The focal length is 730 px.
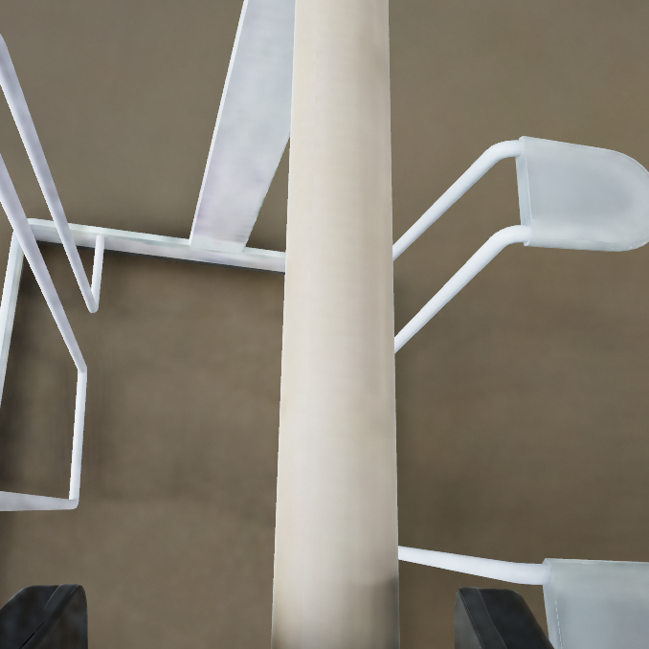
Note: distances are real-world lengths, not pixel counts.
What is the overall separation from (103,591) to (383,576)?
180 millimetres

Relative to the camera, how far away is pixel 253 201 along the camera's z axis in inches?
8.84

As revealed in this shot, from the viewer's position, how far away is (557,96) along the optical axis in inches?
13.77

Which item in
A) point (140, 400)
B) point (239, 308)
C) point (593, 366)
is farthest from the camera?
point (593, 366)

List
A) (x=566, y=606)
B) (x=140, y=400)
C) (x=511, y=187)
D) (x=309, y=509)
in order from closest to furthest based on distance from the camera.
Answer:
1. (x=309, y=509)
2. (x=566, y=606)
3. (x=140, y=400)
4. (x=511, y=187)

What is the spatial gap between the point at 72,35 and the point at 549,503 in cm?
25.9

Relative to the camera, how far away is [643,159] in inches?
13.79

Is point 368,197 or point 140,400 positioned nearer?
point 368,197

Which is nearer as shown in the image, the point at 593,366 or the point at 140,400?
the point at 140,400

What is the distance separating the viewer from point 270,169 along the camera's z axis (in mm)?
207

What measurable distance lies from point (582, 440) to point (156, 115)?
21.1 cm

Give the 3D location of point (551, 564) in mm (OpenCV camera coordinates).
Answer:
(31, 33, 100)

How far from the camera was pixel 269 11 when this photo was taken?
150 millimetres

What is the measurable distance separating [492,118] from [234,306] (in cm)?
15.4

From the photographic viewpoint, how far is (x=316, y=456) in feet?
0.249

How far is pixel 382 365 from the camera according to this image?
8.1 cm

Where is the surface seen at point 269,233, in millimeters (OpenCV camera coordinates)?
(-21, -35, 284)

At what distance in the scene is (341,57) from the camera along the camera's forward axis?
0.093 meters

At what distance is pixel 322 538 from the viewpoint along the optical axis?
73mm

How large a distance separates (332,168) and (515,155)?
50 millimetres

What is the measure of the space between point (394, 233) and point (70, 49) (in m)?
0.146

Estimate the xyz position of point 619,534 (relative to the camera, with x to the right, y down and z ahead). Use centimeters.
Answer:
(11.3, 8.1, 28.1)
